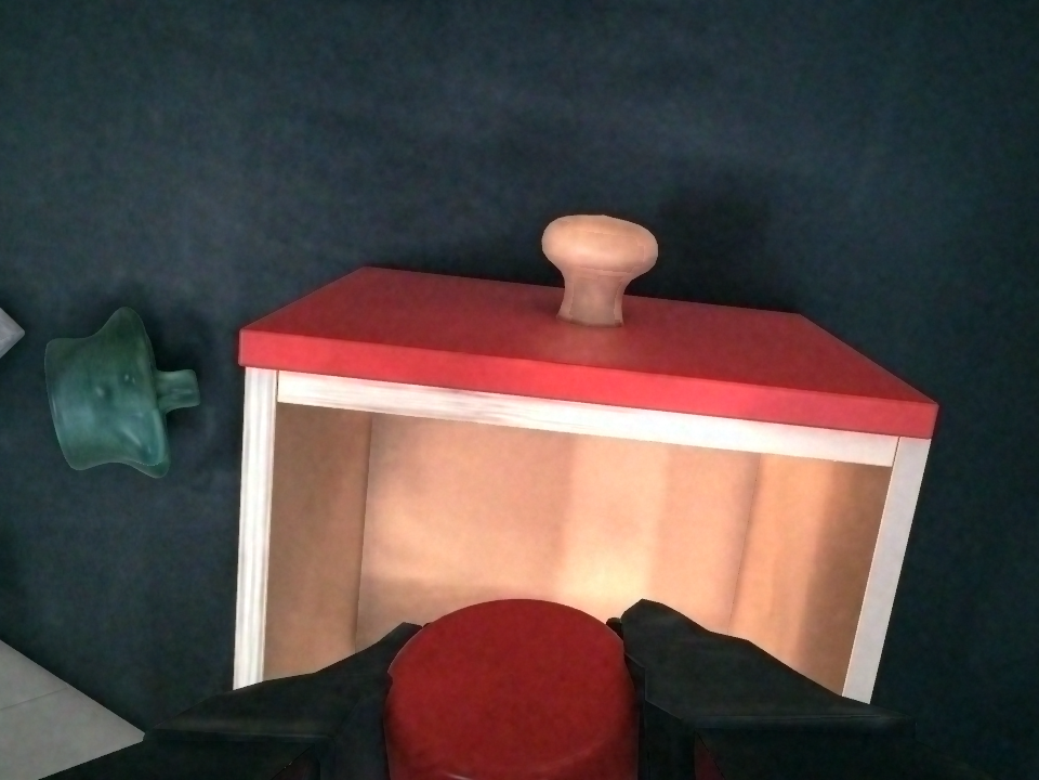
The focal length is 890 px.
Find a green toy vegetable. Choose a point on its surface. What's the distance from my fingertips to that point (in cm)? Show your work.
Where the fingertips would meet: at (528, 648), depth ≈ 8.4 cm
Green toy vegetable: at (113, 366), depth ≈ 20.3 cm
Forward = object depth - fingertip depth = 20.3 - 8.4 = 11.9 cm
Right of the fingertips ≈ -9.9 cm
Down from the fingertips ≈ -3.0 cm
Distance = √(forward² + right² + down²) = √(11.9² + (-9.9)² + (-3.0)²) = 15.8 cm
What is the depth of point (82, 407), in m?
0.203
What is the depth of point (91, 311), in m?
0.230
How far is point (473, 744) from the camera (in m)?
0.061
